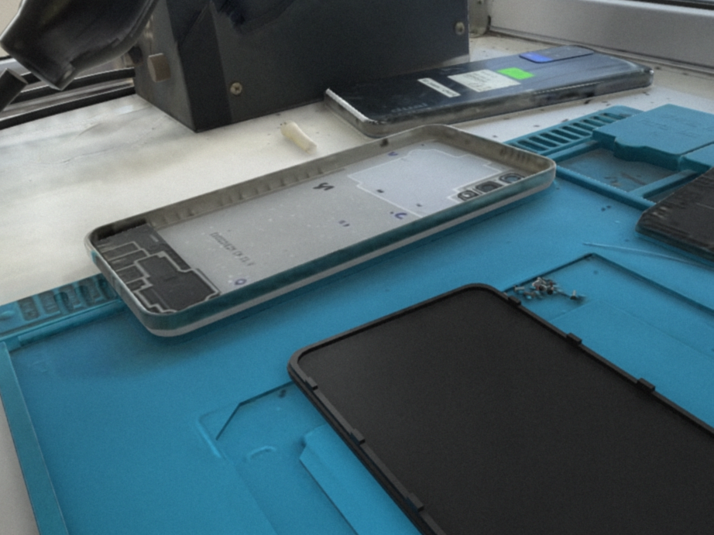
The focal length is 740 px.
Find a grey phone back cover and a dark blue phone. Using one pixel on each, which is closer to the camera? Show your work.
Grey phone back cover: at (259, 242), depth: about 25.9 cm
Dark blue phone: at (437, 97), depth: about 38.1 cm
Depths: 25.9 < 38.1
Closer: grey phone back cover
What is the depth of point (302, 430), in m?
0.18
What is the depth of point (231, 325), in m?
0.22
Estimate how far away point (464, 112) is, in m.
0.37
